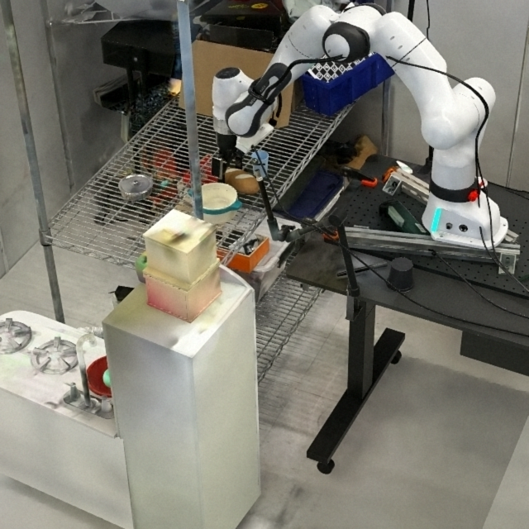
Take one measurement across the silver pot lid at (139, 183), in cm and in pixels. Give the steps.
Physical size ≈ 9.9 cm
Edges: (118, 183), (152, 183)
Size in pixels = 152 − 118 = 34 px
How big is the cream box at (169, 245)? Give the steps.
Physical size ≈ 19.4 cm
Edges: (142, 235), (215, 264)
Size in pixels = √((215 − 142)² + (264 − 235)²) = 79 px
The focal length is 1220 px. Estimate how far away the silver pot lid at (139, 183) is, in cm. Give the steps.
Distance from the camera = focal length × physical size ÷ size in pixels = 1220 × 9.9 ÷ 34 = 355.2 cm
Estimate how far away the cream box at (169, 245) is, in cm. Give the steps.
Distance from the camera = focal length × physical size ÷ size in pixels = 1220 × 19.4 ÷ 79 = 299.6 cm
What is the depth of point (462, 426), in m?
3.772
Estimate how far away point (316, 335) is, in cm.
410.5
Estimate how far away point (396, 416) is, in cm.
381.1
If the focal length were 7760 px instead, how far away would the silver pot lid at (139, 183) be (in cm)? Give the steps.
Distance from the camera = focal length × physical size ÷ size in pixels = 7760 × 9.9 ÷ 34 = 2259.5 cm
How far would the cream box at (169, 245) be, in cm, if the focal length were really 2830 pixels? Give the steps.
Distance from the camera = focal length × physical size ÷ size in pixels = 2830 × 19.4 ÷ 79 = 695.0 cm
